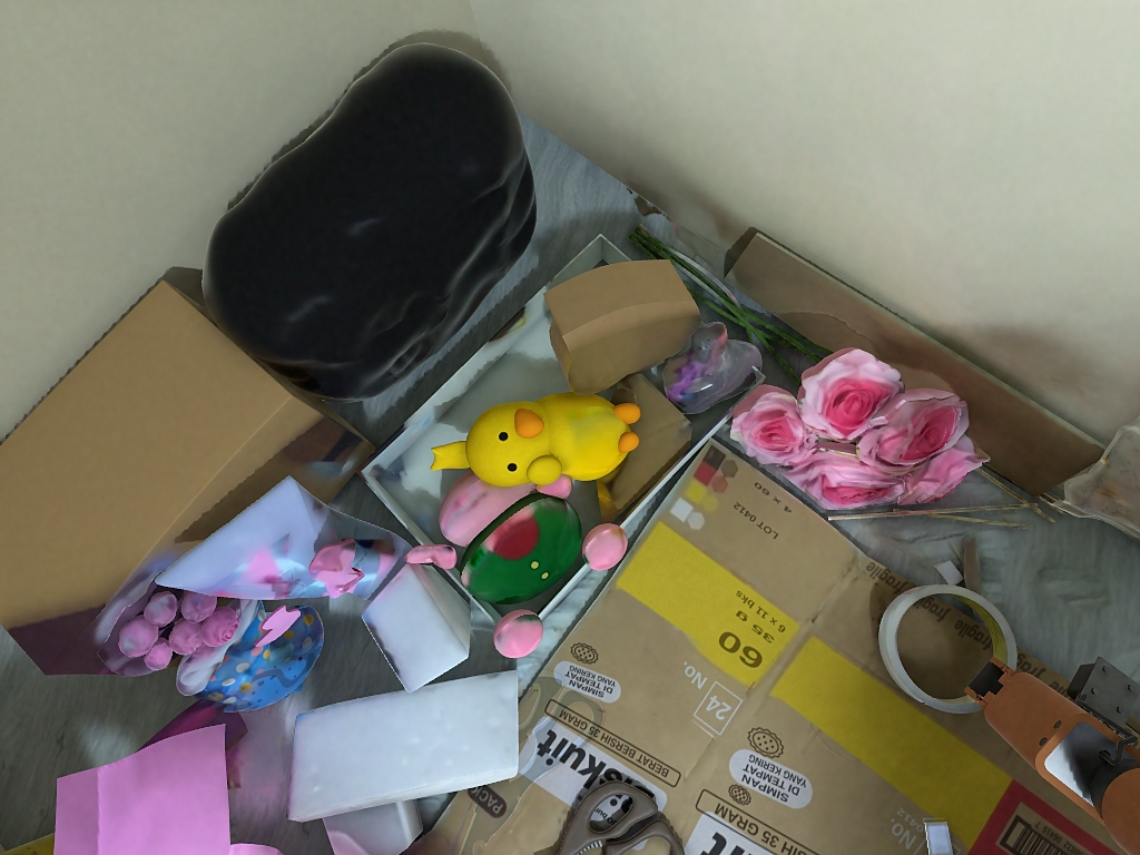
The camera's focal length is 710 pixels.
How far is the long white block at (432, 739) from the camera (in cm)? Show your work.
Real size ≈ 16.7 cm
Edge pixels: (290, 768), (517, 722)
Size in the image = √((517 - 290)² + (768 - 722)²) = 232 px
Distance from the camera = focal length × real size / size in the image = 710 × 16.7 / 232 = 51.1 cm
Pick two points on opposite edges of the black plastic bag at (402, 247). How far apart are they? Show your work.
Real size ≈ 19.9 cm
Edge pixels: (300, 144), (471, 316)
Size in the image = √((471 - 300)² + (316 - 144)²) = 243 px
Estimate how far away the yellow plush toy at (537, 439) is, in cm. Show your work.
Real size ≈ 16.5 cm
Edge pixels: (432, 451), (632, 430)
Size in the image = √((632 - 432)² + (451 - 430)²) = 201 px
Distance from the camera = focal length × real size / size in the image = 710 × 16.5 / 201 = 58.3 cm
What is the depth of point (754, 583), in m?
0.61
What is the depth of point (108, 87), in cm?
44.6
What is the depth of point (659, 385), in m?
0.67
